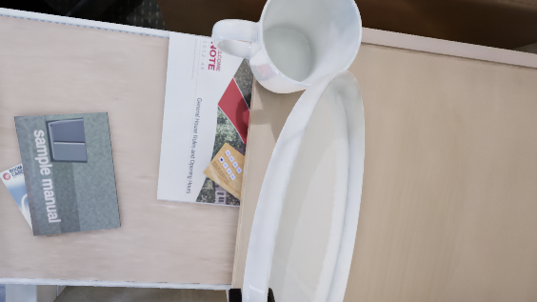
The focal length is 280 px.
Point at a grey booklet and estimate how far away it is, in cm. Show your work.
Location: (67, 196)
Edges: (60, 114), (74, 232)
Size in the image = sqrt((74 - 60)^2 + (232 - 114)^2) = 119 px
True size ≈ 15.3 cm
Distance from the camera = focal length * true size / size in the image = 280 * 15.3 / 119 = 36.0 cm
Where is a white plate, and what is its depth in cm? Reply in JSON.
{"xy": [324, 216], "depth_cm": 25.3}
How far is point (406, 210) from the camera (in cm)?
38.3
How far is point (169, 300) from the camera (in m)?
0.579
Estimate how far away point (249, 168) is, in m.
0.352
